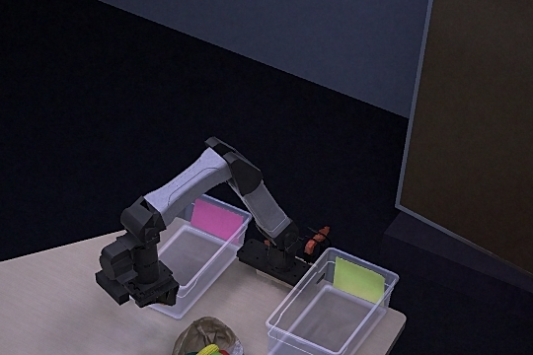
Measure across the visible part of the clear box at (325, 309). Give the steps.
Physical span ≈ 19.5 cm
Edge pixels: (295, 285), (365, 340)
Apparent span = √((365 − 295)² + (340 − 285)²) = 89 px
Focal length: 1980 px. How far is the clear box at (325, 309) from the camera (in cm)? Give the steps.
Depth = focal length × physical span ÷ apparent span = 1980 × 19.5 ÷ 89 = 433.8 cm
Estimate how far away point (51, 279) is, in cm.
442.4
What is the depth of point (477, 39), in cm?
533.3
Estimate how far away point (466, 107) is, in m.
5.472
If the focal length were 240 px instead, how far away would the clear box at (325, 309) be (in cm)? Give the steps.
Depth = focal length × physical span ÷ apparent span = 240 × 19.5 ÷ 89 = 52.6 cm
